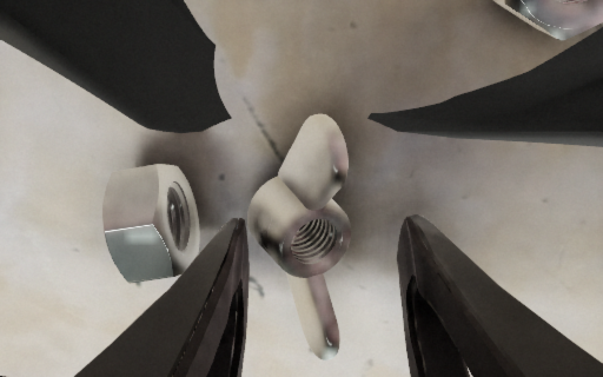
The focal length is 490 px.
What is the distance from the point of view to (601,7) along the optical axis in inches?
3.36

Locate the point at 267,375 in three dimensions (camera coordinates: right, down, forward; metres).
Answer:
(-0.010, 0.056, 0.148)

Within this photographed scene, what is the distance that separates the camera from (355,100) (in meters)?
0.107

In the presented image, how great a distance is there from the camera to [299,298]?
11.1 cm

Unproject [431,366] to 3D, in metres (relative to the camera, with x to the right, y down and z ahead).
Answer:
(0.025, 0.035, 0.095)

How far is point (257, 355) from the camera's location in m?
0.144

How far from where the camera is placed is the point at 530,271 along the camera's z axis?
5.08 inches

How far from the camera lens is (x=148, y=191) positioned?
98mm

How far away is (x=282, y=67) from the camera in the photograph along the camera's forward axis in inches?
4.06

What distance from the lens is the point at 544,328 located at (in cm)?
6.8

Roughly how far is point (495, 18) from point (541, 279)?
0.071 metres

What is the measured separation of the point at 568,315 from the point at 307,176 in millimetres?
92

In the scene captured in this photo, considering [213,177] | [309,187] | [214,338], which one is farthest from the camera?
[213,177]

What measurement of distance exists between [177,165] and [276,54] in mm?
35

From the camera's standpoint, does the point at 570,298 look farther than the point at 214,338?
Yes

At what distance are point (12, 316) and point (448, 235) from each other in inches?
4.76

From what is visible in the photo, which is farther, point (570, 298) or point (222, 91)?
point (570, 298)
